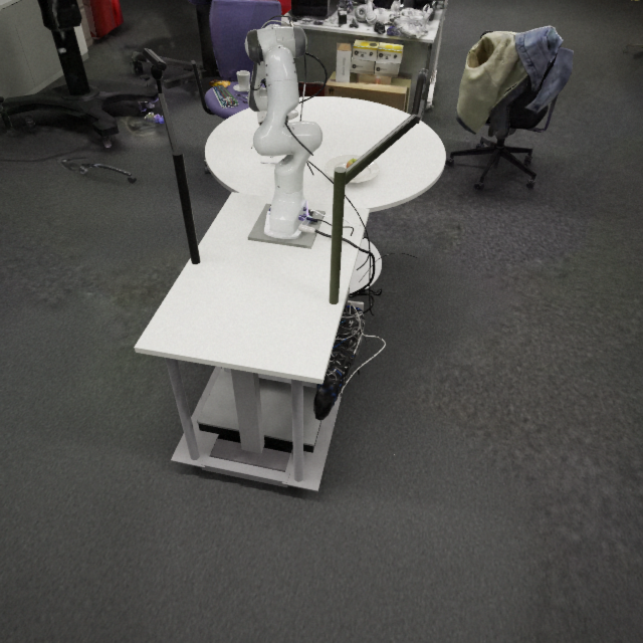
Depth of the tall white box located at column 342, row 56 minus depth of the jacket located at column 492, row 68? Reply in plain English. About 0.78 meters further away.
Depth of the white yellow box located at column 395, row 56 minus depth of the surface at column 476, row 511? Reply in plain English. About 1.89 meters further away.
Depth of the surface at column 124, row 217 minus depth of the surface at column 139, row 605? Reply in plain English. About 1.67 meters further away.
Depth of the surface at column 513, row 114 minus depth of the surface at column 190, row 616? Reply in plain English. About 1.75 meters further away.
